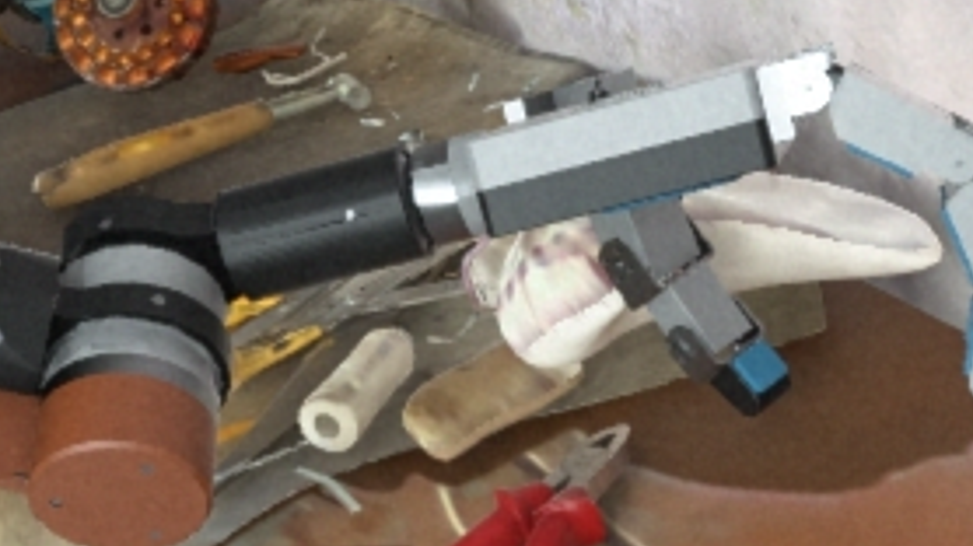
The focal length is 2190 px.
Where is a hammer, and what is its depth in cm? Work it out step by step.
Location: (134, 155)
Edges: (35, 192), (362, 84)
Size in pixels = √((362 - 35)² + (192 - 84)²) = 344 px
Actual size ≈ 23.1 cm
Distance = focal length · actual size / size in pixels = 2190 · 23.1 / 344 = 147.1 cm
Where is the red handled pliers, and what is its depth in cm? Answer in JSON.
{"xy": [523, 512], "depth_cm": 91.9}
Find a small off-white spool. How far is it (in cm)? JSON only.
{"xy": [362, 376], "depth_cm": 105.6}
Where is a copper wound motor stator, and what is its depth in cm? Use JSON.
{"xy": [110, 47], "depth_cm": 166.7}
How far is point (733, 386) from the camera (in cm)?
93.6
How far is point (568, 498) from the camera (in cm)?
90.9
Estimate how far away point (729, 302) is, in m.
0.946
